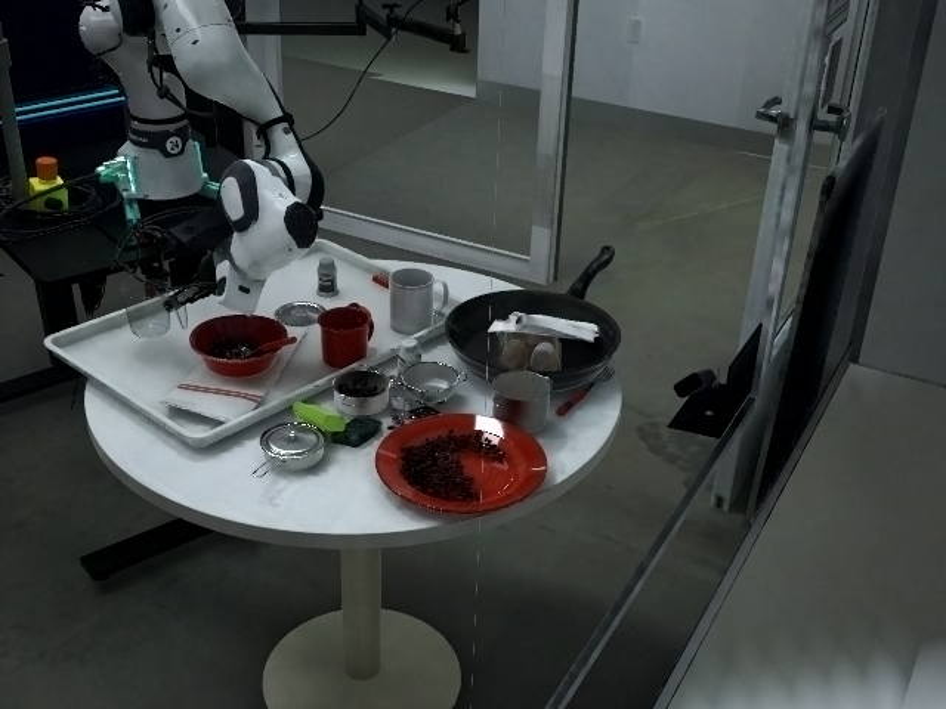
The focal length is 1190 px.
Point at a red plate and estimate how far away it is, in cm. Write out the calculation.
Position in the image: (521, 483)
Edge pixels: (375, 463), (548, 463)
Size in pixels = 548 - 375 = 173 px
Actual size: about 25.9 cm
Distance from the camera = focal length * actual size / size in pixels = 1190 * 25.9 / 173 = 178.2 cm
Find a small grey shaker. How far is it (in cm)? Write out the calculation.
Position in the image: (325, 291)
Edge pixels: (328, 257), (328, 298)
Size in pixels = 298 - 257 = 41 px
Actual size: about 8.0 cm
Distance from the camera = focal length * actual size / size in pixels = 1190 * 8.0 / 41 = 232.2 cm
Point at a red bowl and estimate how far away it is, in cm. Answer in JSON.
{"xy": [231, 327], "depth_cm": 207.8}
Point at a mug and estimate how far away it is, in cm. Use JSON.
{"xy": [413, 309], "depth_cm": 213.6}
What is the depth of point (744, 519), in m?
2.93
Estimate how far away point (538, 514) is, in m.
2.92
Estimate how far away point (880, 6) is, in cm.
301.4
